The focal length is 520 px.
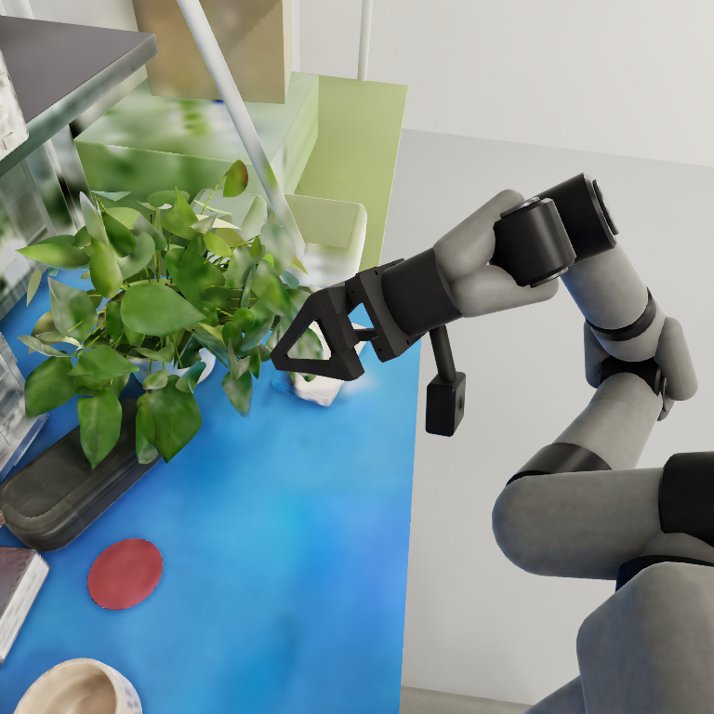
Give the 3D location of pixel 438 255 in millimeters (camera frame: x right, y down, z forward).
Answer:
(57, -72, 368)

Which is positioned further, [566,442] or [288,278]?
[288,278]

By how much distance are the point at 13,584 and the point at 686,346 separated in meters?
0.772

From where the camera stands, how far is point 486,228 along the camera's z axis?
36.6cm

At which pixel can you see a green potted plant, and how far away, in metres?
(148, 337), 0.758 metres

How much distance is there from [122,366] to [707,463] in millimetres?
567

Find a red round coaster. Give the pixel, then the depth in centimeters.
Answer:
(136, 565), 64.9 centimeters

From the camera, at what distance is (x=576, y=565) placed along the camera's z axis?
39.3cm

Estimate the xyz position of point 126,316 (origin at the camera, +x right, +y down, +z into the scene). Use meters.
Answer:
(-0.268, -0.047, 0.607)

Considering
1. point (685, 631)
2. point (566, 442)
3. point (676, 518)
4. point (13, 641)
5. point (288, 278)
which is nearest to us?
point (685, 631)

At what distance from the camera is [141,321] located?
60.9cm

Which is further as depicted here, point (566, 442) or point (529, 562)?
point (566, 442)

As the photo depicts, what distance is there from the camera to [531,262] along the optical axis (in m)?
0.361

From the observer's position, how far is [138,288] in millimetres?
610

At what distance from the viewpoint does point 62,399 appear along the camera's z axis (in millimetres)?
648

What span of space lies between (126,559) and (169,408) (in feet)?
0.639

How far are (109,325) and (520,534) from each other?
1.702 feet

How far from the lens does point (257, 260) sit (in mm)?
694

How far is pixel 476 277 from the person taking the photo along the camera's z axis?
1.199 ft
